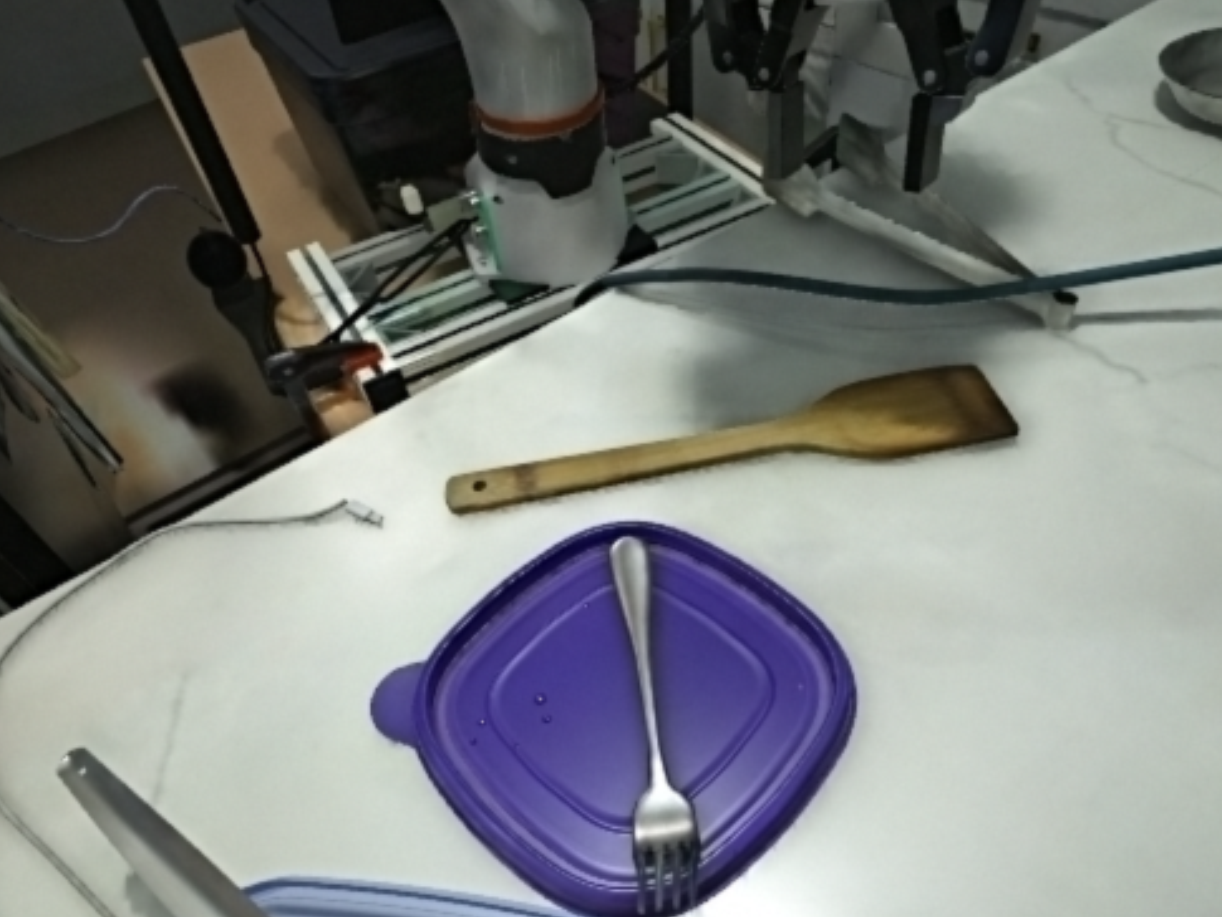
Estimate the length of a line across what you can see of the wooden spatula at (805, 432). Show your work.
True size ≈ 29.8 cm
Edges: (446, 498), (1000, 397)
Size in pixels = √((1000 - 446)² + (498 - 397)²) = 563 px
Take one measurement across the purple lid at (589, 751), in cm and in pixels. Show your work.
True size ≈ 16.9 cm
Edges: (484, 846), (778, 584)
Size in pixels = √((778 - 484)² + (846 - 584)²) = 394 px
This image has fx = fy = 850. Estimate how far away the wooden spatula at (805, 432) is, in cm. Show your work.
Distance from the camera = focal length × true size / size in pixels = 850 × 29.8 / 563 = 45.0 cm
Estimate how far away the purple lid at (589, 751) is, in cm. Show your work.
Distance from the camera = focal length × true size / size in pixels = 850 × 16.9 / 394 = 36.5 cm
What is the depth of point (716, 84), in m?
1.58
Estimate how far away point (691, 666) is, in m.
0.38
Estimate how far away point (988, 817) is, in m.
0.32
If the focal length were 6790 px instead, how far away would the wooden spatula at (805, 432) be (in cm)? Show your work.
Distance from the camera = focal length × true size / size in pixels = 6790 × 29.8 / 563 = 359.4 cm
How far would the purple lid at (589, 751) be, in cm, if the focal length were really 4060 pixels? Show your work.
Distance from the camera = focal length × true size / size in pixels = 4060 × 16.9 / 394 = 174.1 cm
